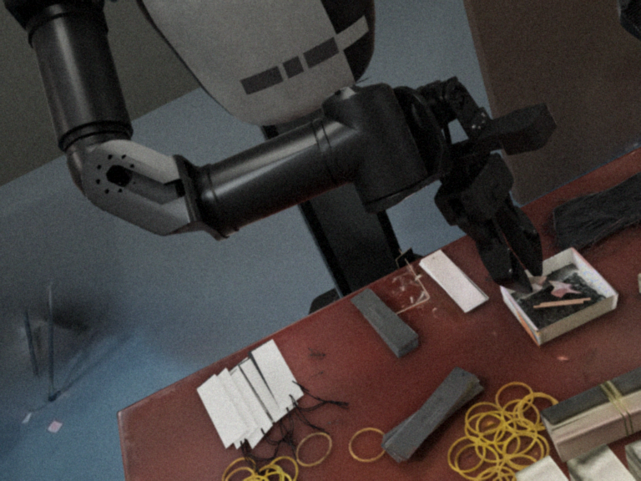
**Which is nearer in depth, the spot at 158,408 or the spot at 300,282?
Options: the spot at 300,282 | the spot at 158,408**
the spot at 158,408

**Could you estimate how far the white hangtag at pixel 233,397 is from the camera?
Options: 51.3 centimetres | 104.1 centimetres**
104.1 centimetres

**Camera-to-spot at 302,453 range?
Options: 94.0 centimetres | 204.7 centimetres | 19.8 centimetres | 43.1 centimetres**
94.0 centimetres

**The spot at 188,246 and the grey card at pixel 383,318: which of them is farther from the lens?
Options: the spot at 188,246 | the grey card at pixel 383,318**
the spot at 188,246

**Distance from camera: which is greater, the spot at 367,441 or the spot at 603,99?
Options: the spot at 367,441 | the spot at 603,99**
the spot at 603,99

**Report the point-to-point distance between the grey card at pixel 383,318 and the white hangtag at pixel 233,397.
Options: 92.4 centimetres | 58.1 centimetres | 23.0 centimetres | 36.6 centimetres**
23.0 centimetres

